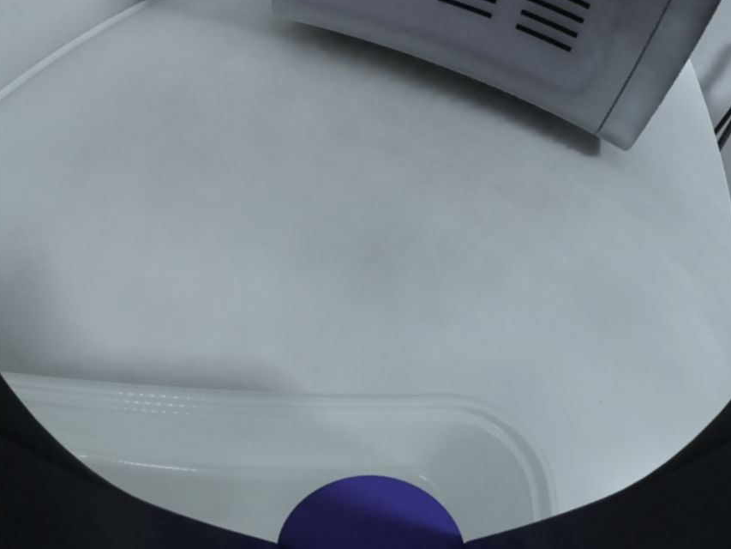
I want to know how far the spot at (536,337) is from the camera.
Answer: 0.177 m
I want to know how far the spot at (473,268) is from the camera.
Answer: 0.193 m
camera to the spot at (5,275) distance pls
Answer: 0.162 m
the spot at (701,189) vs the spot at (1,329), which is further away
Answer: the spot at (701,189)
The spot at (80,163) and the spot at (572,136): which of them is farther from the lens?
Answer: the spot at (572,136)
